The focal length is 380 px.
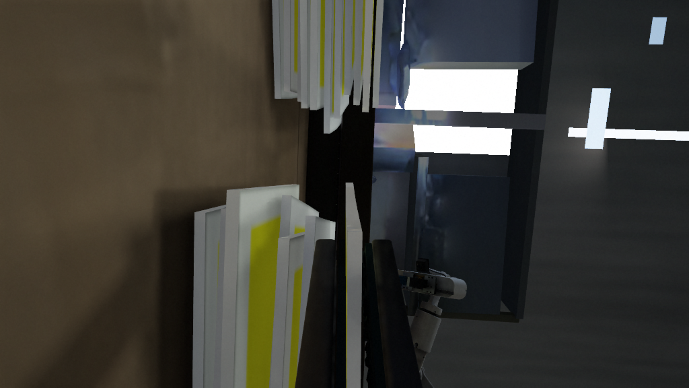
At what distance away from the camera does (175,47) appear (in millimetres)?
124

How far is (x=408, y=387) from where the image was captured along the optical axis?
7.5 cm

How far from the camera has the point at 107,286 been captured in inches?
3.87

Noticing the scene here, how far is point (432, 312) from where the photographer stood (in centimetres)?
105.5

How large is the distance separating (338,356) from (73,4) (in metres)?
0.10

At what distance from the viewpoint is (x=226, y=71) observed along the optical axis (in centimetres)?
16.3

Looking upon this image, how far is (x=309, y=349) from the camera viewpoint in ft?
0.27

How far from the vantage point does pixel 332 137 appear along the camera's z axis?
368mm

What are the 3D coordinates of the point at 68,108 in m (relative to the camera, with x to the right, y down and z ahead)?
(-0.061, -0.019, 0.084)

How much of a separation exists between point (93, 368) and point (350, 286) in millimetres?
68

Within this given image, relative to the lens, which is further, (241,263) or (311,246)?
(311,246)

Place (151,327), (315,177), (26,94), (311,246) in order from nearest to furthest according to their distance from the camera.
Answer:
(26,94), (151,327), (311,246), (315,177)

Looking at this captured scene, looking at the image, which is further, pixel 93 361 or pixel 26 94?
pixel 93 361

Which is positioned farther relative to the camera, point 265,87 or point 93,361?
point 265,87

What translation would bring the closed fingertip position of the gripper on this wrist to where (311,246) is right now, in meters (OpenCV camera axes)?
(-0.016, -0.002, 0.029)

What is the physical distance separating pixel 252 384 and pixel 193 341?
0.03 meters

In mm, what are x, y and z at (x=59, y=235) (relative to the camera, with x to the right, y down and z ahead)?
(-62, 9, 83)

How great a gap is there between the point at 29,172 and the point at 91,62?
1.20 inches

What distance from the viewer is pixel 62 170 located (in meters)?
0.08

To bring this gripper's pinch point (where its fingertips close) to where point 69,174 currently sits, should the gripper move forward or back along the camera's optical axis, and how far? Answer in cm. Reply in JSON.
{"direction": "back", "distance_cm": 3.6}

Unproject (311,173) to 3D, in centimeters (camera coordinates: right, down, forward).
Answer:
(-3.2, -2.0, 37.1)

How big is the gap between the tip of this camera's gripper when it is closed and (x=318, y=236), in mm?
44

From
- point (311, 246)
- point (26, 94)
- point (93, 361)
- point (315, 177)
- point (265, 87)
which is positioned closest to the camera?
point (26, 94)

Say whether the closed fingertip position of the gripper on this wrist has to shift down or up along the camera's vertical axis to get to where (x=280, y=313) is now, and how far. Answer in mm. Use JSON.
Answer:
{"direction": "down", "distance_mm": 19}

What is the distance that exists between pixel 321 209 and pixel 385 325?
11.26 inches

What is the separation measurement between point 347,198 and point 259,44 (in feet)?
0.35

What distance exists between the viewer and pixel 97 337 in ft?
0.31
